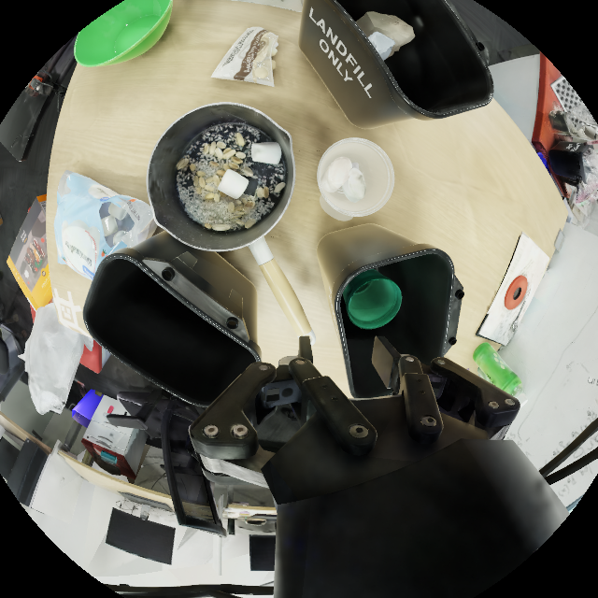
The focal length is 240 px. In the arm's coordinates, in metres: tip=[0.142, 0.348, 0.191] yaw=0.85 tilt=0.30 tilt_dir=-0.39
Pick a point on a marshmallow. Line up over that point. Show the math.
Marshmallow: pixel (232, 184)
Where the gripper would land: (305, 253)
Offset right in the image ≈ -0.096 m
Offset up in the image ≈ 0.103 m
Image right, in the arm's axes = (cos(yaw), sin(yaw)) = (cos(0.85), sin(0.85)) = (0.660, 0.751)
Image up, in the arm's axes = (-sin(yaw), cos(yaw)) = (-0.751, 0.660)
Move = offset right × image right + offset up × image up = -0.096 × (0.660, 0.751) + 0.103 × (-0.751, 0.660) = (-0.141, -0.004) m
Goal = tip + move = (0.142, 0.348) + (-0.141, -0.004) = (0.001, 0.344) m
Length of the move = √((-0.141)² + (-0.004)²) = 0.141 m
Lined up to begin with (within 0.02 m)? 0.141 ≥ 0.02, so no
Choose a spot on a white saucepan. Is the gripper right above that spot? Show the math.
White saucepan: pixel (166, 191)
Where the gripper would land: (305, 253)
Offset right in the image ≈ -0.184 m
Offset up in the image ≈ 0.105 m
Image right, in the arm's axes = (cos(yaw), sin(yaw)) = (cos(0.85), sin(0.85)) = (0.660, 0.751)
Image up, in the arm's axes = (-sin(yaw), cos(yaw)) = (-0.751, 0.660)
Move = offset right × image right + offset up × image up = -0.184 × (0.660, 0.751) + 0.105 × (-0.751, 0.660) = (-0.200, -0.069) m
Goal = tip + move = (0.142, 0.348) + (-0.200, -0.069) = (-0.058, 0.279) m
Length of the move = √((-0.200)² + (-0.069)²) = 0.212 m
Lined up (within 0.02 m)? 0.212 ≥ 0.02, so no
